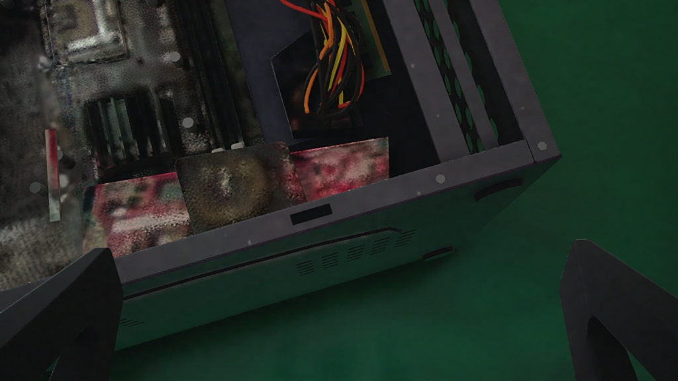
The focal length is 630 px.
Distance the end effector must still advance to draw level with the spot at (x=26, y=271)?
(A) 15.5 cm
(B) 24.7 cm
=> (A) 15.5 cm
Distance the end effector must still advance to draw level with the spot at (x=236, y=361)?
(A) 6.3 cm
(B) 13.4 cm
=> (B) 13.4 cm
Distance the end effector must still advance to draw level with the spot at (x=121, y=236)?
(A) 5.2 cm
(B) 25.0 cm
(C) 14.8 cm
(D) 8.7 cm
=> (C) 14.8 cm
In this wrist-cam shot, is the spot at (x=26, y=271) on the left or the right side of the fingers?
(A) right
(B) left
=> (B) left
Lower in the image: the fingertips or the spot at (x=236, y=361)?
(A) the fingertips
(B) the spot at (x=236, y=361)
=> (B) the spot at (x=236, y=361)
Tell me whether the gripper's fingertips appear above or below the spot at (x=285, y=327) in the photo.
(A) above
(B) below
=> (A) above
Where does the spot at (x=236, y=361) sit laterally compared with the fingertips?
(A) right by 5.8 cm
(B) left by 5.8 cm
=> (B) left by 5.8 cm
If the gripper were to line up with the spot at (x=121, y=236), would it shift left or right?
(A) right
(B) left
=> (B) left
